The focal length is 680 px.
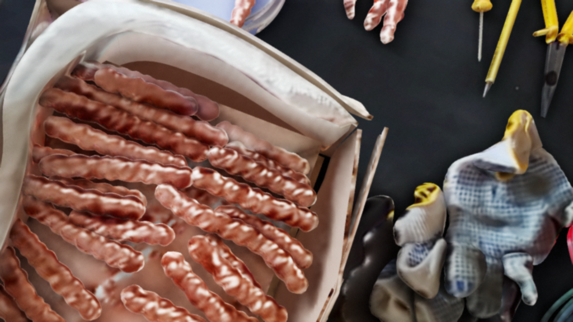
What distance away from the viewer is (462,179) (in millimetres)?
648

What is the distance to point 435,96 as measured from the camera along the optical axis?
683mm

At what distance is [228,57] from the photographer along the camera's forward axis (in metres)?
0.49

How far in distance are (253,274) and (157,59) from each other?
20.0 centimetres

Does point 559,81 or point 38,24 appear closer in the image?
point 38,24

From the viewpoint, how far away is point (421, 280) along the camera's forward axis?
58.9cm

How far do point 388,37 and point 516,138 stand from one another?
15.9 cm

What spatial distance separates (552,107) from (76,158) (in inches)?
18.14

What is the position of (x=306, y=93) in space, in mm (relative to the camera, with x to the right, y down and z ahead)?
(15, -49, 493)

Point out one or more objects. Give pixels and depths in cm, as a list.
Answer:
- reddish-brown twisted stick [177,140]: 51.7 cm
- grey work gloves [527,215]: 65.3 cm
- short orange screwdriver [484,5]: 67.9 cm
- yellow long-nose pliers [552,53]: 68.0 cm

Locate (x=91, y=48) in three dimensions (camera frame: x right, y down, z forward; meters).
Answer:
(-0.149, -0.086, 0.519)

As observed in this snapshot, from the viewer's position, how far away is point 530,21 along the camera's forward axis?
2.282 feet

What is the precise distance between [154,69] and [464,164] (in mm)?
304

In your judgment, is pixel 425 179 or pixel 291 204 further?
pixel 425 179

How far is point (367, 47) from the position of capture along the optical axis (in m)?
0.69

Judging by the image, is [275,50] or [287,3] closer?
[275,50]

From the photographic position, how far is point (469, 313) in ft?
2.07

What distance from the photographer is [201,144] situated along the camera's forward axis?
52.1 cm
